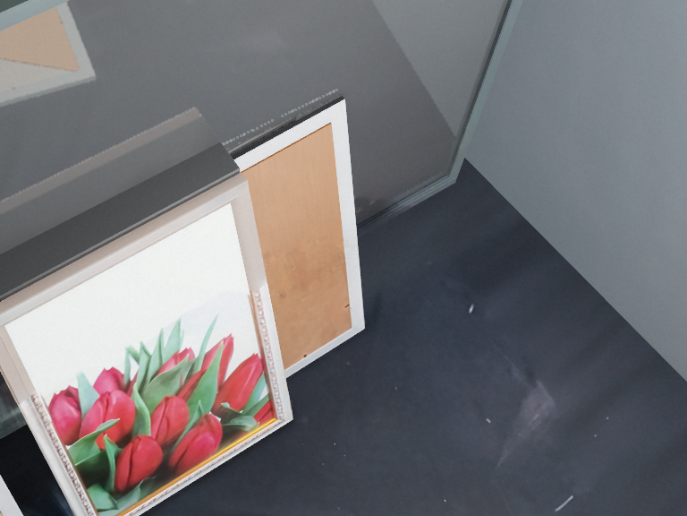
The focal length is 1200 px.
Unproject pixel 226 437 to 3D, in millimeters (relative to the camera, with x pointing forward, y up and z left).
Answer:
(1723, -258, 168)

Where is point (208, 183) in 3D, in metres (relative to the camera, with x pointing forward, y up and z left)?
(1.383, 0.086, 0.156)

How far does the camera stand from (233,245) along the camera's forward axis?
1461 millimetres

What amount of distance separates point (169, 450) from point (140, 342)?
0.24 meters

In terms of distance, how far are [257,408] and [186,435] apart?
117 mm

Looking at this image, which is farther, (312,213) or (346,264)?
(346,264)

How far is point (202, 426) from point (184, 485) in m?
0.11

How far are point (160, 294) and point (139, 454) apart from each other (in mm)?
294

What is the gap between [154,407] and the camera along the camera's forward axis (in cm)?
157.3

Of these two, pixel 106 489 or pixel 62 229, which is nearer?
pixel 62 229

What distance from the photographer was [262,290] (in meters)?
1.54

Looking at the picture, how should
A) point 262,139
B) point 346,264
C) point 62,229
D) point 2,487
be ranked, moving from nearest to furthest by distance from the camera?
point 62,229 → point 262,139 → point 2,487 → point 346,264

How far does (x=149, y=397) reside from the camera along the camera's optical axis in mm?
1554

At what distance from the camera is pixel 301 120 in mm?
1472

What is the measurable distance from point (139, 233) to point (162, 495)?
0.51 m

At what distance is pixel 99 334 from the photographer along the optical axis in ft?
4.65

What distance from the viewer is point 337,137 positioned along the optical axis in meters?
1.53

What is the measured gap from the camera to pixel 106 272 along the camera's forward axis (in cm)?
135.8

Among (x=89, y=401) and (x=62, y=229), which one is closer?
(x=62, y=229)

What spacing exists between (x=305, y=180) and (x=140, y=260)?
266 mm

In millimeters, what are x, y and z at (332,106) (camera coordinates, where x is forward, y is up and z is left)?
(1485, 188, 14)

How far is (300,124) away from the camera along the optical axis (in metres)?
1.47

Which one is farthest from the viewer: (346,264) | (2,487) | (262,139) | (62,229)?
(346,264)
